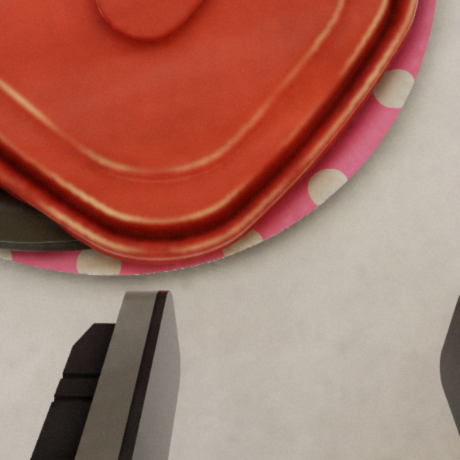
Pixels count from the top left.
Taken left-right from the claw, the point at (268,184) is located 0.006 meters left.
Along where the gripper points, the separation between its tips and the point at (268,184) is 0.098 meters.
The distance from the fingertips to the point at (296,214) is 0.102 meters.
